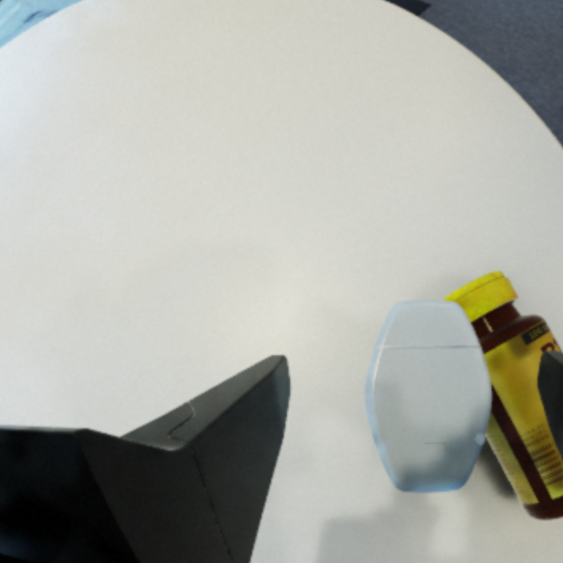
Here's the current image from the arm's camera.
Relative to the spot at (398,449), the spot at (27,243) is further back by 206 millimetres.
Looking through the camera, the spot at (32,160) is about 322 millimetres away.
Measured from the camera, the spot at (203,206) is 262 millimetres away.
